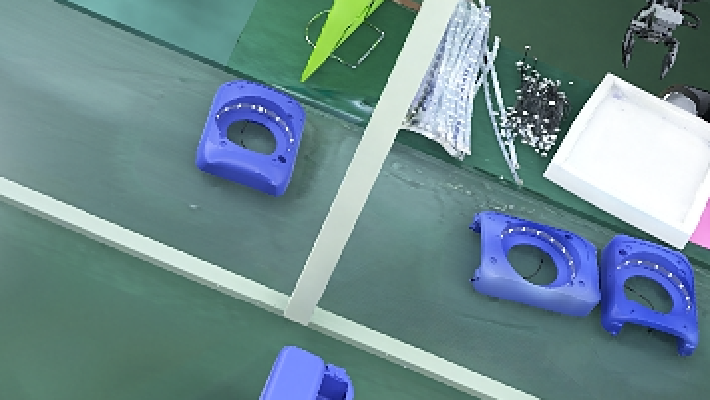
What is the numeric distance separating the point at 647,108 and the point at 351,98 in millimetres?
641

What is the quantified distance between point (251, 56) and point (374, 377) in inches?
29.23

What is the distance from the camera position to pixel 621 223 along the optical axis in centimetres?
314.2

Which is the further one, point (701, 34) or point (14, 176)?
point (701, 34)

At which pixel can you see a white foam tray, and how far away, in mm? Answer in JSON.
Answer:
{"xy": [645, 164], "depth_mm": 3257}

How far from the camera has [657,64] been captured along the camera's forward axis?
15.922 ft

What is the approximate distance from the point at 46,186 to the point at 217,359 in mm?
428

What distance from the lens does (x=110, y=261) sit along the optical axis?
2.685m

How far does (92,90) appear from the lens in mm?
2951

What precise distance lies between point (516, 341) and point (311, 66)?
0.657 meters

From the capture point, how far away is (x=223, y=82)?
10.104ft

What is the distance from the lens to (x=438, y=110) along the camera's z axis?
123.88 inches

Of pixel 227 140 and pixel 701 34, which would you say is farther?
pixel 701 34

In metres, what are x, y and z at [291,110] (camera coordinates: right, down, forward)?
(-0.115, -0.162, 3.005)

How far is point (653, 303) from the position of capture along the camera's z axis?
3.038m

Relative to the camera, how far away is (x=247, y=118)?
9.833 feet

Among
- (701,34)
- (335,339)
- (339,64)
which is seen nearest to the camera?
(335,339)

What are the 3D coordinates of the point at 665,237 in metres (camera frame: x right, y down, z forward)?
(0.575, 0.070, 3.133)
